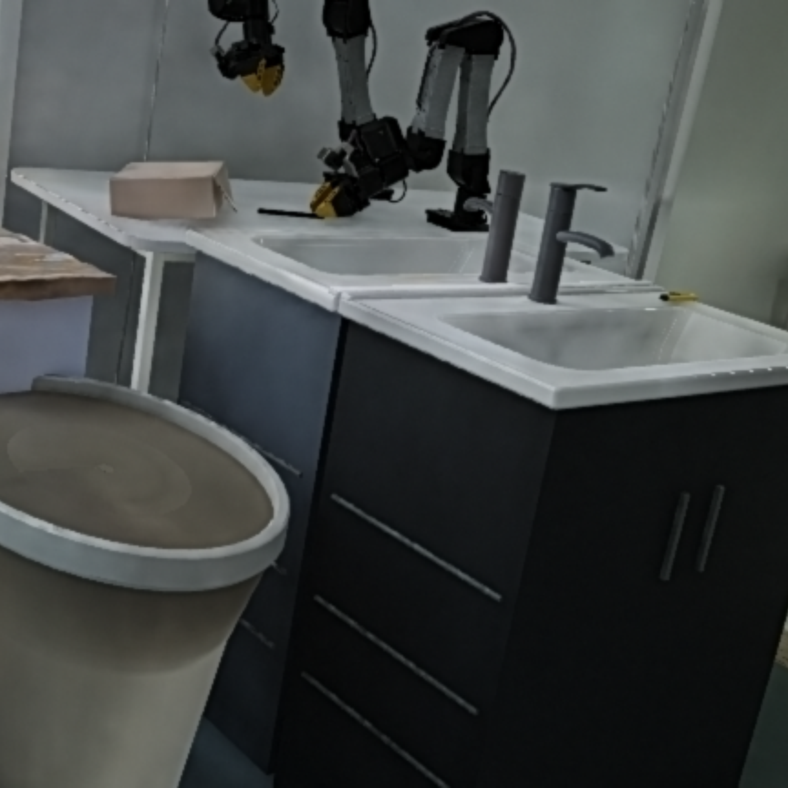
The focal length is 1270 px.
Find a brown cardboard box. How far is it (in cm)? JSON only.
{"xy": [148, 179], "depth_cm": 220.6}
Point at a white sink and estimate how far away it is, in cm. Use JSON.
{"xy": [473, 258], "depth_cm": 239.0}
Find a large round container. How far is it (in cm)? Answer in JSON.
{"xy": [82, 679], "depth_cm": 158.5}
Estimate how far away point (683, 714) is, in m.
1.924
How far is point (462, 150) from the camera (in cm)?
255.4
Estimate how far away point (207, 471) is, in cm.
179.9
